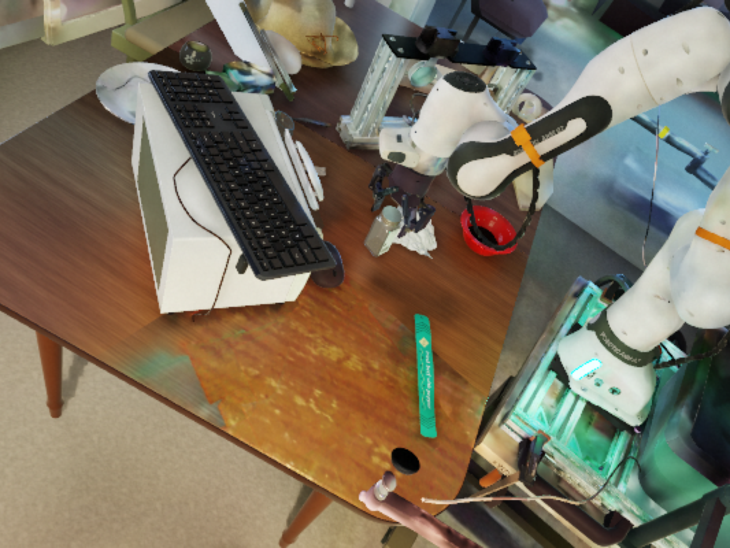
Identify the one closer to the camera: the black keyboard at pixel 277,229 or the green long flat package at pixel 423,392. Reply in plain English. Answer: Pretty sure it's the black keyboard.
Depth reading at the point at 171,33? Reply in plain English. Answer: Approximately 1.94 metres.
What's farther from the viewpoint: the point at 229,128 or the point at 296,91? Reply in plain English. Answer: Looks like the point at 296,91.
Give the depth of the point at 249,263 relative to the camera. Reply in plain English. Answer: It's about 0.82 metres away.
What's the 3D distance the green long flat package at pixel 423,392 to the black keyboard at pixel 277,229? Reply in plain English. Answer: ~0.41 metres
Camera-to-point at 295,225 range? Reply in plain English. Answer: I'd estimate 0.90 metres.
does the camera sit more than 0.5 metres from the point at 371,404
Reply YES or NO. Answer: YES
